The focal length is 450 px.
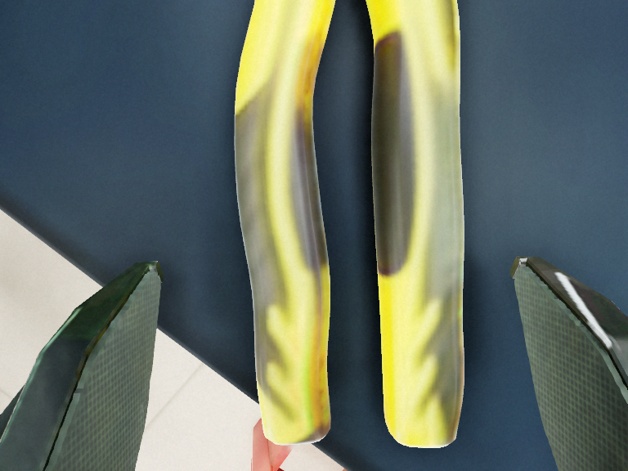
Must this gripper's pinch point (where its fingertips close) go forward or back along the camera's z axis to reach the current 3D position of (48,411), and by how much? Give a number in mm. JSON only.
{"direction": "back", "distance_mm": 37}

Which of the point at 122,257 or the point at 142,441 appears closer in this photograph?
the point at 122,257

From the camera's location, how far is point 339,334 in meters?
0.12

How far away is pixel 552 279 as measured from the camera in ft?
0.28

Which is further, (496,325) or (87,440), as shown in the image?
(496,325)

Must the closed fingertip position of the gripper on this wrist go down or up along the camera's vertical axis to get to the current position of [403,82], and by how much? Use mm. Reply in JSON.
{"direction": "up", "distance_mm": 39}

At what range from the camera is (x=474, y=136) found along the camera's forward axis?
0.12 meters

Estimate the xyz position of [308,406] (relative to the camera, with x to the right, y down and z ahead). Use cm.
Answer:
(-0.1, 4.0, 10.6)

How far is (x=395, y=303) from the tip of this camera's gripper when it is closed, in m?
0.02

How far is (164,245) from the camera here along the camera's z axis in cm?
12.0

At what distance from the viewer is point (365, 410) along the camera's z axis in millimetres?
127

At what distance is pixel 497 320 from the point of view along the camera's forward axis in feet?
0.40

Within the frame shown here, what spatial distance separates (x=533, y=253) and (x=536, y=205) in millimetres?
13

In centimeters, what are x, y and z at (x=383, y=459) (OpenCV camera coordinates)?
(2.0, 6.5, 13.0)

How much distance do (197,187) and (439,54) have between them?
0.07 meters

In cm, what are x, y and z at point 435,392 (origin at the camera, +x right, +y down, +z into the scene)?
(2.8, 3.6, 10.4)

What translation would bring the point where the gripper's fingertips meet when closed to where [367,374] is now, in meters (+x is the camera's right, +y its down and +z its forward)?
(0.009, 0.032, 0.027)

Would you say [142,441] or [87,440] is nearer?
[87,440]

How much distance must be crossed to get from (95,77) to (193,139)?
29 millimetres

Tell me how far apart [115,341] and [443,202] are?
0.229 ft

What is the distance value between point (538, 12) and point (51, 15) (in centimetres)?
12.0

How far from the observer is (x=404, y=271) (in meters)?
0.10

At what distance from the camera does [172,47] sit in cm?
11.2

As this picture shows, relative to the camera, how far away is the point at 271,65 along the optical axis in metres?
0.10

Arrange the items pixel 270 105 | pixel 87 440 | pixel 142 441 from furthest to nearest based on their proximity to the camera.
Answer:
pixel 142 441 → pixel 270 105 → pixel 87 440

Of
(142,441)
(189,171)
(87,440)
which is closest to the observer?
(87,440)
